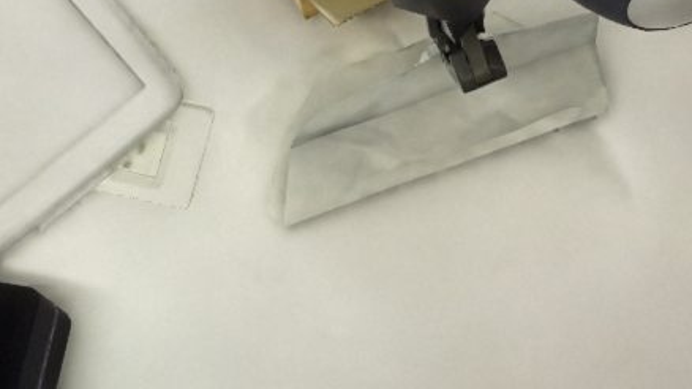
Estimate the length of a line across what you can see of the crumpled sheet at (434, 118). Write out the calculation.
Real span ≈ 9.0 cm
Opposite edges: (408, 45), (451, 165)
Span in pixels = √((451 - 408)² + (165 - 45)²) = 127 px
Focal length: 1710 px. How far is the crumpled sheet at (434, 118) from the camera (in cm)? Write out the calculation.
Distance = focal length · real span / span in pixels = 1710 · 9.0 / 127 = 121.2 cm
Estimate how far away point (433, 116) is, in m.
1.111
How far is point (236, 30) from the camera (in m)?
1.174
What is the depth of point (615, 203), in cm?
109.6
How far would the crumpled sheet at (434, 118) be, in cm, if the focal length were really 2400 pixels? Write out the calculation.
Distance = focal length · real span / span in pixels = 2400 · 9.0 / 127 = 170.1 cm
